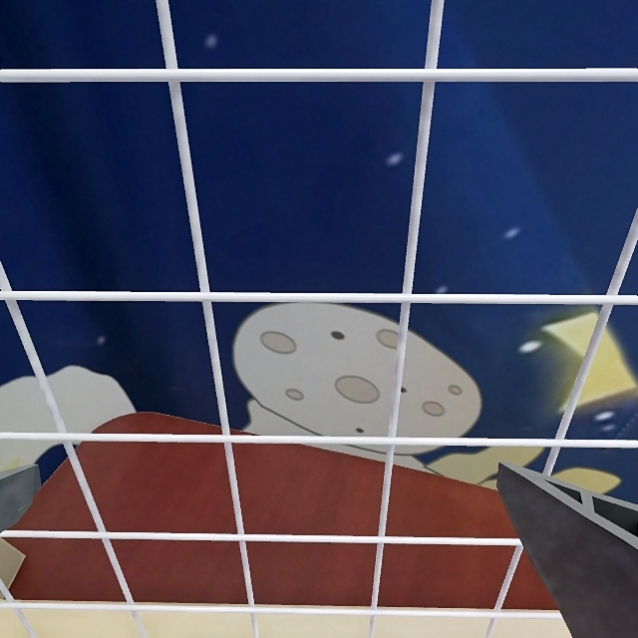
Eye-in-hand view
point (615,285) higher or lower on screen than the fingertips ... higher
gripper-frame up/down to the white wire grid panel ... 3.0 inches up
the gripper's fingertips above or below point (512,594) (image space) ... above
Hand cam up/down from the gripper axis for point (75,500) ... down
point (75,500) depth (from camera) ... 13.3 inches
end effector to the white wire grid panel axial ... 1.1 inches
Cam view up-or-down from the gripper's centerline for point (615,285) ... up
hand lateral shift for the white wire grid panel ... 0.8 inches to the left
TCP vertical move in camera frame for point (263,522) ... down
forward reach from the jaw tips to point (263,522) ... 8.2 inches
